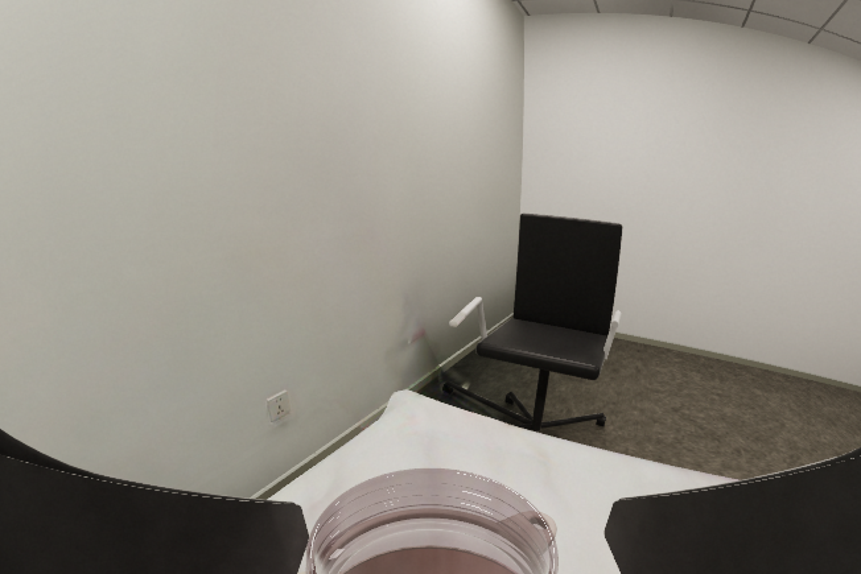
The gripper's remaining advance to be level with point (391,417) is 0.383 metres.
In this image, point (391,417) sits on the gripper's left.
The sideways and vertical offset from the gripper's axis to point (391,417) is 0.067 metres left and 0.188 metres down.
